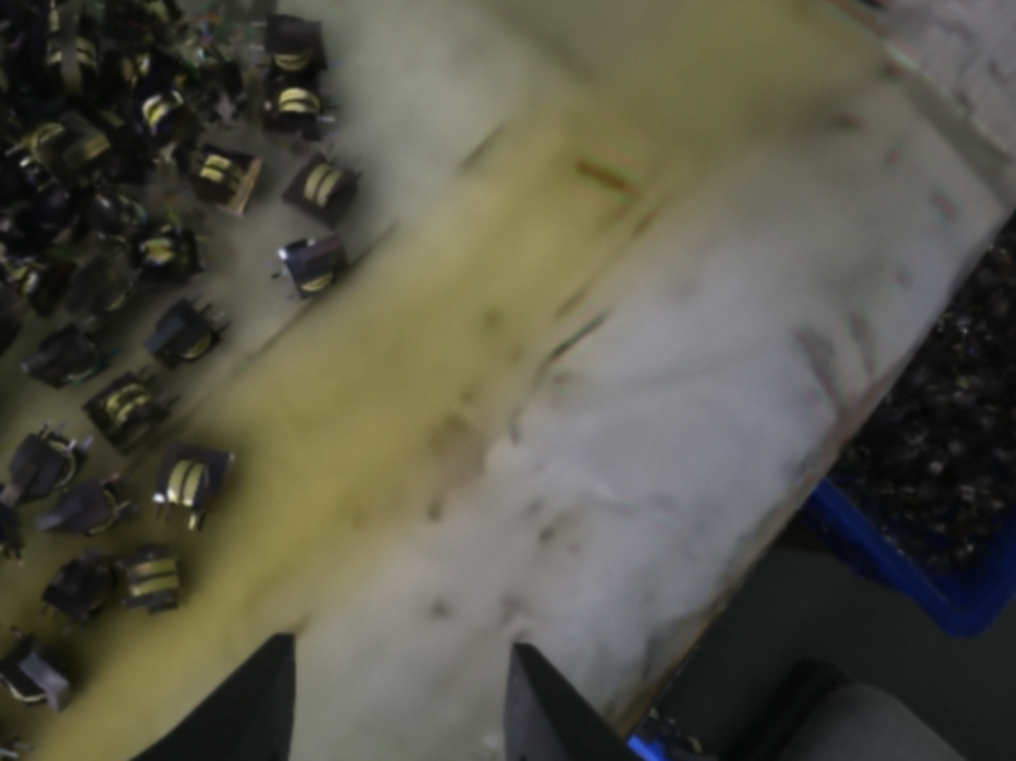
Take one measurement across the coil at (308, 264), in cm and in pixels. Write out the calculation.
True span ≈ 1.4 cm
Edges: (297, 241), (322, 291)
Span in pixels = √((322 - 297)² + (291 - 241)²) = 56 px
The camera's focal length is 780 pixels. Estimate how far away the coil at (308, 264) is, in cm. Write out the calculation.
Distance from the camera = focal length × true span / span in pixels = 780 × 1.4 / 56 = 19.5 cm
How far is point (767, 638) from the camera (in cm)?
88.4
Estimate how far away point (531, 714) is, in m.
0.092
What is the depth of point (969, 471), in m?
0.494
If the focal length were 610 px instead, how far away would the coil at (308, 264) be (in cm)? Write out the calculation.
Distance from the camera = focal length × true span / span in pixels = 610 × 1.4 / 56 = 15.2 cm
